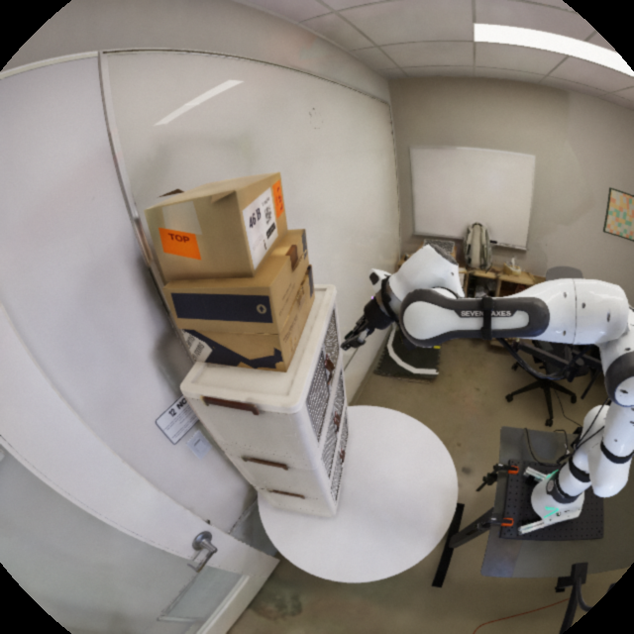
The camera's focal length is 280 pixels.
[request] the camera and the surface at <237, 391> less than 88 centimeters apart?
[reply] Yes.
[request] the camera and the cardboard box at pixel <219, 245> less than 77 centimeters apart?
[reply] Yes.
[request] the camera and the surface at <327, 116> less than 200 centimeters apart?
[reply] Yes.
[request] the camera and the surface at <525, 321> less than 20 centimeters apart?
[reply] No.
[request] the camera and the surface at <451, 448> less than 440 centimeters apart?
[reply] Yes.
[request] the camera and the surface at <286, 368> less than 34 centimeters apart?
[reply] No.
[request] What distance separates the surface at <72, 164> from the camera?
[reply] The camera is 36.2 centimeters from the surface at <72, 164>.
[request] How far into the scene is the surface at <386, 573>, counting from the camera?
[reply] Looks like 70.3 centimeters.
